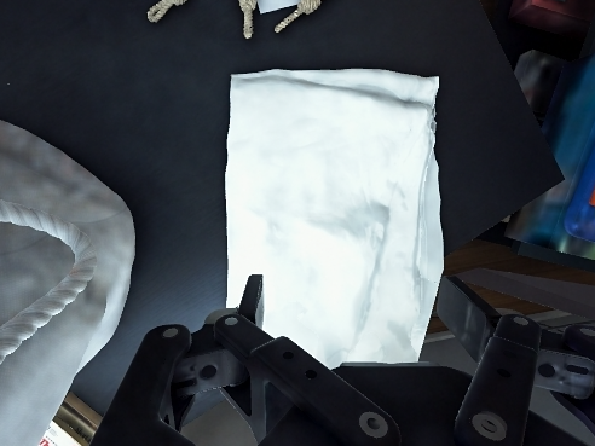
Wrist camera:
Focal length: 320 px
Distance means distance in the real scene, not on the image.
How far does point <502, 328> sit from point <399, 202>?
0.306 m
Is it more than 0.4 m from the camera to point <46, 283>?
no
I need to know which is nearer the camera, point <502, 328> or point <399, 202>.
point <502, 328>
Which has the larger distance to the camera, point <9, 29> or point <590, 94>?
point <590, 94>
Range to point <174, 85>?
0.370 m
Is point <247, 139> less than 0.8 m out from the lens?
yes
